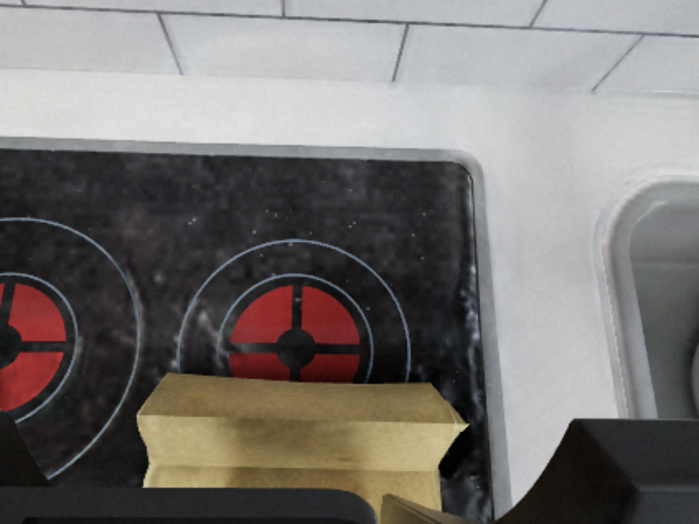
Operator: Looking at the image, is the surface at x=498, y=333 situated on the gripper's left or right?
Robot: Right
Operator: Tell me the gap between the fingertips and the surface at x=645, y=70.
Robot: Approx. 23.9cm
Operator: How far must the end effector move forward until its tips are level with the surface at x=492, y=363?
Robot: Approx. 4.1cm
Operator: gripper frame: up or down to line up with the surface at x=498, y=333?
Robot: Up
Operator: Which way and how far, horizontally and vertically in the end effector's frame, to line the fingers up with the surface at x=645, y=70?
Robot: 16.0cm to the right / 13.7cm up
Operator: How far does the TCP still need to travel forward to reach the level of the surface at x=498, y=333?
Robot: Approx. 5.3cm
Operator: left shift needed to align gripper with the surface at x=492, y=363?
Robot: Nope
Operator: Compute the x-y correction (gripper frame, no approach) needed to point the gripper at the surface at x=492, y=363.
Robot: 7.7cm to the right / 2.7cm up
